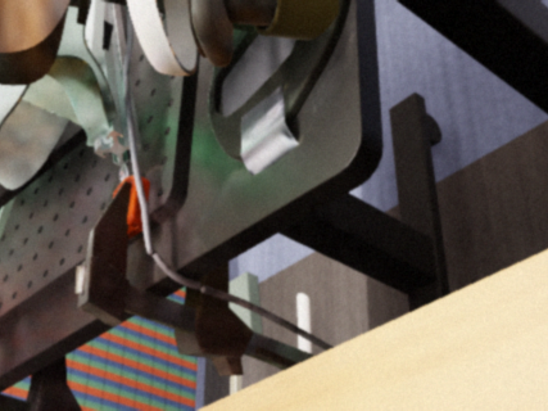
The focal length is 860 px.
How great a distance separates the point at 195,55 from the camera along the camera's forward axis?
489 mm

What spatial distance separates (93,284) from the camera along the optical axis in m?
0.52

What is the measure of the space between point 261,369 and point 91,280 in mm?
1342

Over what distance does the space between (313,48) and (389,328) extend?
0.20 meters

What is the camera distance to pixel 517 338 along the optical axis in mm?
300

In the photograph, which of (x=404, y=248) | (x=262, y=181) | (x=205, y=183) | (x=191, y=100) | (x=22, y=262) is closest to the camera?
(x=262, y=181)

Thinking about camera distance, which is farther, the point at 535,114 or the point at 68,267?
the point at 535,114

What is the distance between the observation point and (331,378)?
0.36 metres

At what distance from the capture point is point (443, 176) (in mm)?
1623

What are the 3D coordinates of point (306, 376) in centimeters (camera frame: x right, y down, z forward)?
(1.4, 7.5, 37.7)

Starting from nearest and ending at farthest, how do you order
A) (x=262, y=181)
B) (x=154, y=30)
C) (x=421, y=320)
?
(x=421, y=320)
(x=154, y=30)
(x=262, y=181)

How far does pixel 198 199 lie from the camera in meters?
0.54

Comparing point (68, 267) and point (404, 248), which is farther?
point (404, 248)

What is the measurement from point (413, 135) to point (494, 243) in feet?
0.83

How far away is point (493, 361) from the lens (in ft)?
1.00

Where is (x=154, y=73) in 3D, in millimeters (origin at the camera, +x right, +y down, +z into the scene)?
(-90, -99, 644)

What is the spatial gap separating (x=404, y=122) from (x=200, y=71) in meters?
1.04

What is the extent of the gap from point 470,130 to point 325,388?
1316mm

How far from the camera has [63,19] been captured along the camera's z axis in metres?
0.48

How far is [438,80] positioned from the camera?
1.74 meters

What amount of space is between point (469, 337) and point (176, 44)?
25.9cm

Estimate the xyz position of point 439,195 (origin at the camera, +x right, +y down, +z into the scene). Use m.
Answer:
(0.310, -0.018, 1.610)
